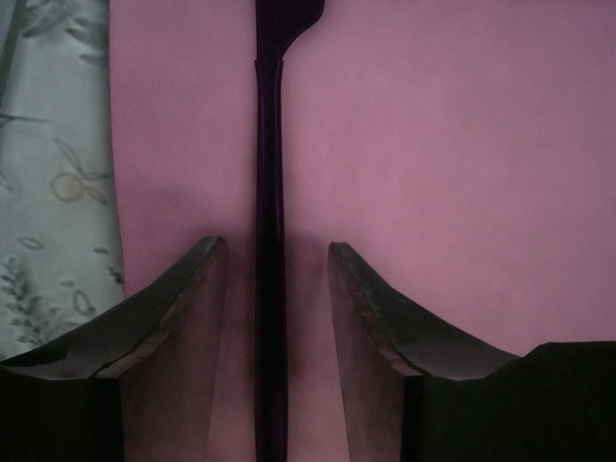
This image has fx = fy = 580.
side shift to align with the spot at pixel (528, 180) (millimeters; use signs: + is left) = -71
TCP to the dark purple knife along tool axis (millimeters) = 52
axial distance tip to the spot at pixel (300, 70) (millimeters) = 45
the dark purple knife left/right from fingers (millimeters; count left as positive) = 1
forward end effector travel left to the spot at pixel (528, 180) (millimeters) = 22
